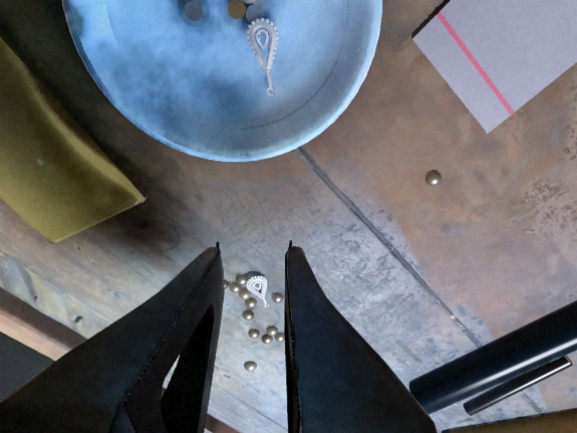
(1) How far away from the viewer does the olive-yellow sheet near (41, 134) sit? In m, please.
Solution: Looks like 0.168 m.
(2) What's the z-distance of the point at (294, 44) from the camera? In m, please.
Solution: Close to 0.143 m.
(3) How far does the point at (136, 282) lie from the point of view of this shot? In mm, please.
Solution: It's 220 mm away.
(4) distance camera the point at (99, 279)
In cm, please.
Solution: It's about 21.9 cm away.
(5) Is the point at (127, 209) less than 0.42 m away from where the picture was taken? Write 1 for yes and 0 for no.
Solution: 1
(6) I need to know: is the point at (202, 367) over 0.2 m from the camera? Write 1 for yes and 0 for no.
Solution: 0
